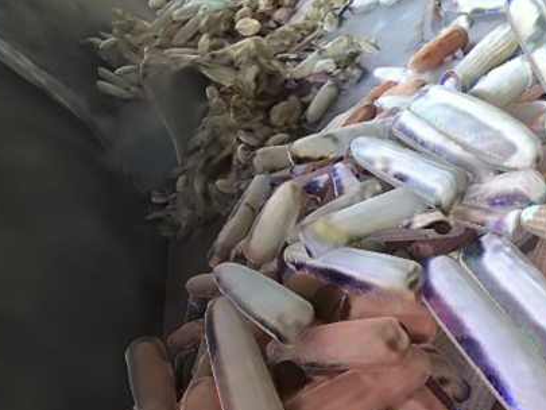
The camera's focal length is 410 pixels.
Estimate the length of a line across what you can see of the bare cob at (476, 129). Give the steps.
Physical size ≈ 4.8 cm
Edge pixels: (465, 148), (492, 105)
Size in pixels = √((492 - 465)² + (148 - 105)²) = 51 px
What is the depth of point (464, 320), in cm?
31.0
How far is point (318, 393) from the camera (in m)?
0.33
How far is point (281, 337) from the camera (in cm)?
34.2
